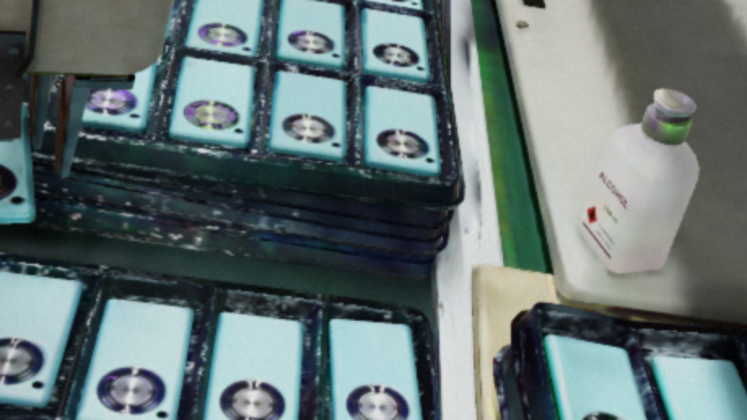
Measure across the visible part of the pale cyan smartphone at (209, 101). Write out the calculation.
Real span ≈ 5.5 cm
Endpoints: (175, 97), (252, 107)
Span in the image = √((252 − 175)² + (107 − 97)²) = 78 px
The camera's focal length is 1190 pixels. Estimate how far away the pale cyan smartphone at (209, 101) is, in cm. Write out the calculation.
Depth = focal length × real span ÷ span in the image = 1190 × 5.5 ÷ 78 = 83.9 cm
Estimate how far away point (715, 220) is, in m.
0.93
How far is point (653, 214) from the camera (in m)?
0.82
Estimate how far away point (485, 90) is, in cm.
114.1
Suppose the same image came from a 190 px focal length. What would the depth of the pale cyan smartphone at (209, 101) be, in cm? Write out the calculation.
Depth = focal length × real span ÷ span in the image = 190 × 5.5 ÷ 78 = 13.4 cm
